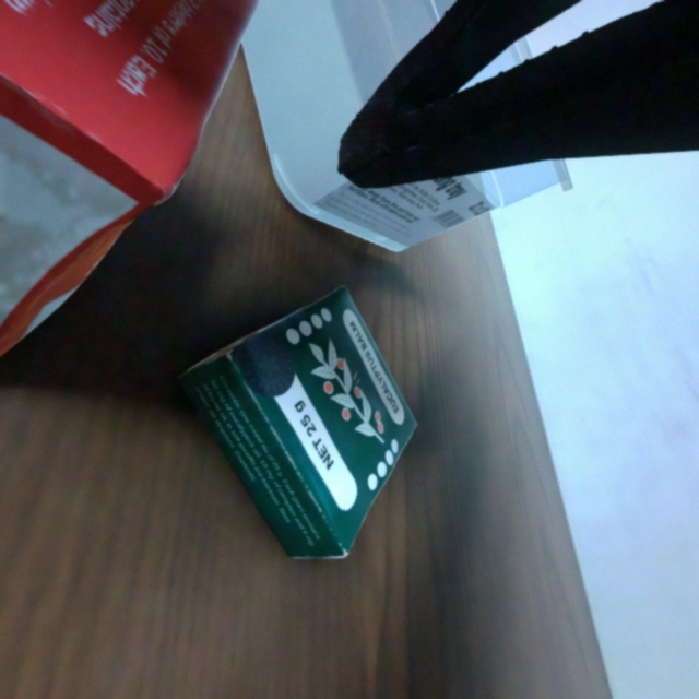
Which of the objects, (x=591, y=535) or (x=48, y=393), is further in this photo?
(x=591, y=535)

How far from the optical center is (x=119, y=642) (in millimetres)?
75

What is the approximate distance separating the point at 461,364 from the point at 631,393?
244mm

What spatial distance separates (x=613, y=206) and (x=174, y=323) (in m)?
0.556

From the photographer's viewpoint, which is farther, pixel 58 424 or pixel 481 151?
pixel 58 424

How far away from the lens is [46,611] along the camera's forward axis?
0.069m

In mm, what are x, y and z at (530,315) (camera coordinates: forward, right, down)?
(490, 237, -45)

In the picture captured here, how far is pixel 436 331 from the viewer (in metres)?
0.261

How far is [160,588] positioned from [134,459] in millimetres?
29

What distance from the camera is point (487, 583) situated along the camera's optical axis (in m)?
0.208

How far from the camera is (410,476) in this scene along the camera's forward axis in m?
0.178

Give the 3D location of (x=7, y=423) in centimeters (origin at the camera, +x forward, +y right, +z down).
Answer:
(7.2, -6.6, 1.4)

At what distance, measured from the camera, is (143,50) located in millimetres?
36

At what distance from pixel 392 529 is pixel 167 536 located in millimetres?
96

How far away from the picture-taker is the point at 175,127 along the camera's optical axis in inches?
1.43

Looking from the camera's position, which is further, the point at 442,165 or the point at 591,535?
the point at 591,535

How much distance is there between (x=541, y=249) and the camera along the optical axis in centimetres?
51.2

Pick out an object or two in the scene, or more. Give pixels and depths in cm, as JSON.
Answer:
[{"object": "dark green small box", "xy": [311, 418], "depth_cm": 10.1}]
